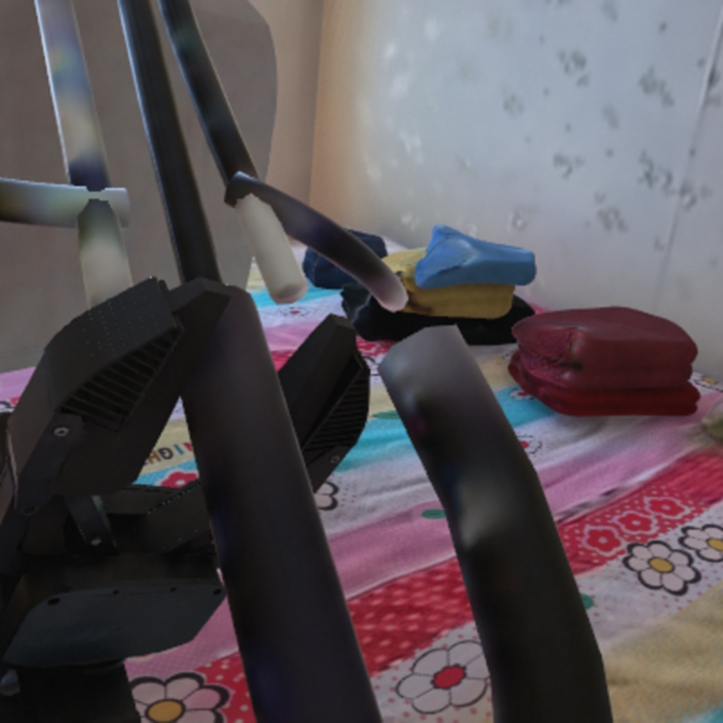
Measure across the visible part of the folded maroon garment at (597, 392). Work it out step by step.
Physical span ≈ 30.1 cm
Edge pixels: (513, 378), (695, 410)
Apparent span = √((695 - 513)² + (410 - 378)²) = 185 px
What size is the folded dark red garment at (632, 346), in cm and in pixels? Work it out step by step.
Physical span ≈ 28.1 cm
Edge pixels: (518, 352), (695, 343)
Apparent span = √((695 - 518)² + (352 - 343)²) = 177 px
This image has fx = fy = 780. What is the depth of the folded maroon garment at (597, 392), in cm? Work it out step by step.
Distance = focal length × physical span / apparent span = 780 × 30.1 / 185 = 126.9 cm
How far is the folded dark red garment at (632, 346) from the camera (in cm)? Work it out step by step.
Distance = focal length × physical span / apparent span = 780 × 28.1 / 177 = 123.8 cm
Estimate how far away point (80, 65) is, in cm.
33.1
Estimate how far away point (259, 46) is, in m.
0.987
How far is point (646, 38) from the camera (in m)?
1.432
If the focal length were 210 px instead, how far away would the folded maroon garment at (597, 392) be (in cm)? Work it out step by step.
Distance = focal length × physical span / apparent span = 210 × 30.1 / 185 = 34.2 cm
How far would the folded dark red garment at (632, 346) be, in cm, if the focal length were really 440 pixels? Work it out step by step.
Distance = focal length × physical span / apparent span = 440 × 28.1 / 177 = 69.9 cm
